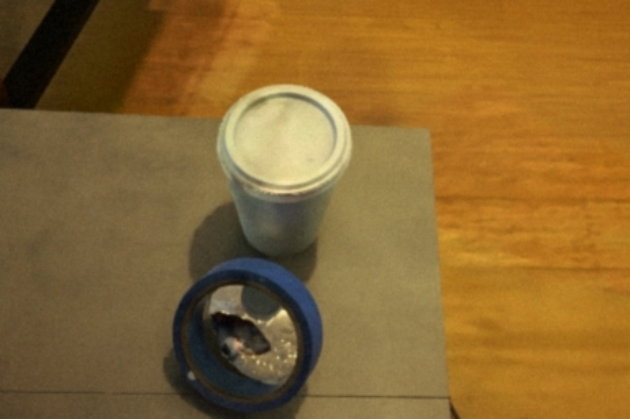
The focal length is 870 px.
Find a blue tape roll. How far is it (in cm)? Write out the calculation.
Pixel: (268, 272)
Endpoints: (205, 397), (288, 272)
Size in pixels = sqrt((288 - 205)**2 + (397 - 272)**2) = 150 px
Actual size ~ 9.8 cm
Depth = focal length * actual size / size in pixels = 870 * 9.8 / 150 = 56.8 cm
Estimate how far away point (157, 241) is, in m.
0.630
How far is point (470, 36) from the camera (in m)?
1.779
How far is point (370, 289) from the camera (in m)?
0.628
